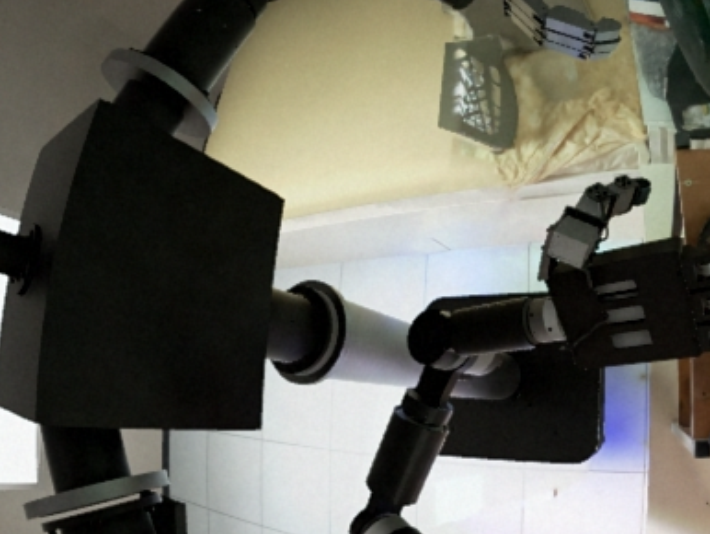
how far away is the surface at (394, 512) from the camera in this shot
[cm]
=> 57.1 cm
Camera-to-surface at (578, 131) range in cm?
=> 126.8 cm
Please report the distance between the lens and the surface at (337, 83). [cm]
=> 191.8 cm
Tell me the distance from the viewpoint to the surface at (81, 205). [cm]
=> 39.7 cm
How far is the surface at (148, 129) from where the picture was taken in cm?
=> 45.9 cm
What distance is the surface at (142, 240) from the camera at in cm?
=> 45.1 cm
